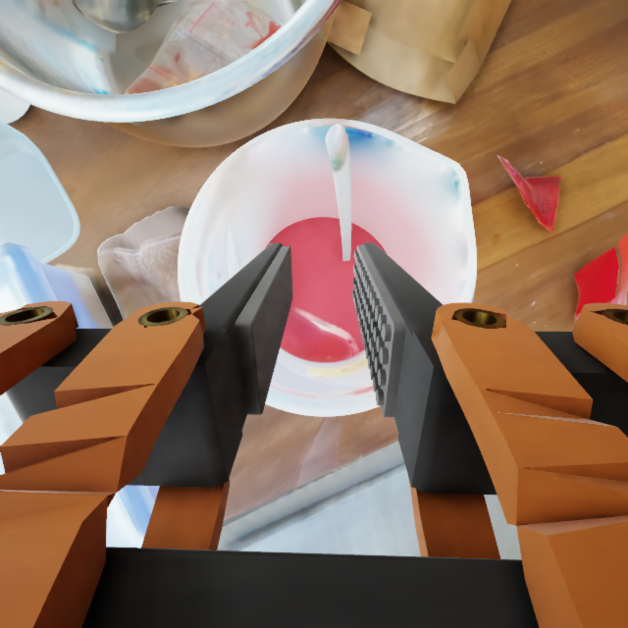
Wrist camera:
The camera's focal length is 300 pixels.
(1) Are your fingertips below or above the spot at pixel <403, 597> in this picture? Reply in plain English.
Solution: The fingertips appear above the spot at pixel <403, 597> in the picture.
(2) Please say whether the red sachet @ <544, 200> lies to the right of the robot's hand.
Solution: yep
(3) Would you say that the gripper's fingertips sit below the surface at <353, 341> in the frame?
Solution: Nope.
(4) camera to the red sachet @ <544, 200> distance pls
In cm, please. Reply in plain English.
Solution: It's roughly 23.0 cm from the lens.
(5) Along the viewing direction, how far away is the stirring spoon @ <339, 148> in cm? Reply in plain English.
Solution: The depth is 11.6 cm.
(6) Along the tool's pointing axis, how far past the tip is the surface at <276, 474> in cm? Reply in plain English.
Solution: Close to 6.4 cm.
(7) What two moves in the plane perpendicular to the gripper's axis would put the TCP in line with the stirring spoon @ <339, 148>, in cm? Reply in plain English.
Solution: Aligning the claw with the stirring spoon @ <339, 148> in the end effector's frame takes 0.6 cm to the right and 4.2 cm up.
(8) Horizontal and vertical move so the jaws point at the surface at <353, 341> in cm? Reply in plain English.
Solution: Shift it 2.0 cm to the right and 6.3 cm down.
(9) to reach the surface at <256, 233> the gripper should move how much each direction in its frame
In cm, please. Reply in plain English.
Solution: The move is 3.8 cm to the left, 0.3 cm up and 6.6 cm forward.
